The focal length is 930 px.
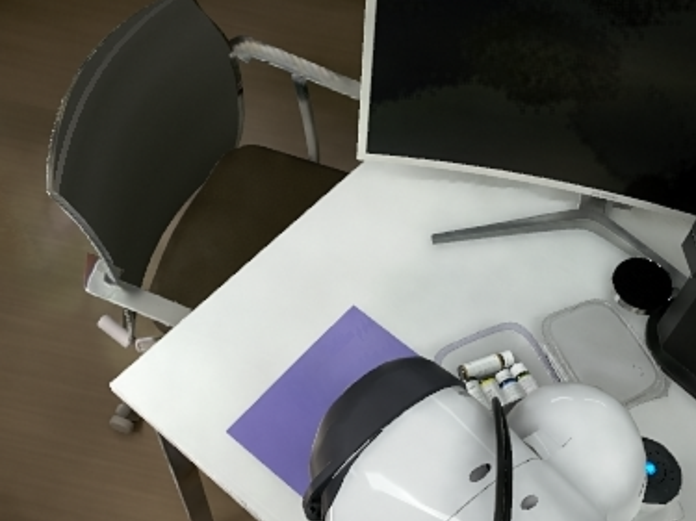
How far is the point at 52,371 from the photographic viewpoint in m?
2.085

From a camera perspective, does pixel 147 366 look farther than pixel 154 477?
No

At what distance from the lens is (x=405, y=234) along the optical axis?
1418mm

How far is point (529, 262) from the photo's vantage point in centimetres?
139.9

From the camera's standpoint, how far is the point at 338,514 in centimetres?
51.8

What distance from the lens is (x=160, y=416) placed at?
125.0 cm

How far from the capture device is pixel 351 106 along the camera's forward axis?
99.37 inches

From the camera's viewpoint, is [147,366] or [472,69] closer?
[472,69]

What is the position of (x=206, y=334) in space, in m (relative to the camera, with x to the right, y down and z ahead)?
(-0.196, 0.104, 1.317)

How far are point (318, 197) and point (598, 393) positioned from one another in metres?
1.197

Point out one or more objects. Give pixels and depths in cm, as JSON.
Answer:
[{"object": "chair", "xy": [132, 162], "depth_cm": 151.1}]

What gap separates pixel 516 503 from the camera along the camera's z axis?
1.602 ft

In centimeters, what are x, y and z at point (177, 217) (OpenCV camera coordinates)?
(-41.3, -10.2, 231.3)

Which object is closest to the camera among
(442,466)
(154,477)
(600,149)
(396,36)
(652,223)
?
(442,466)

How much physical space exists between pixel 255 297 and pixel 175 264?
34.9 cm

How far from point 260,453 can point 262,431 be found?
0.031 meters

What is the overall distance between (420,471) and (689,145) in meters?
0.859

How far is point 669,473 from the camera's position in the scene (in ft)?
2.778
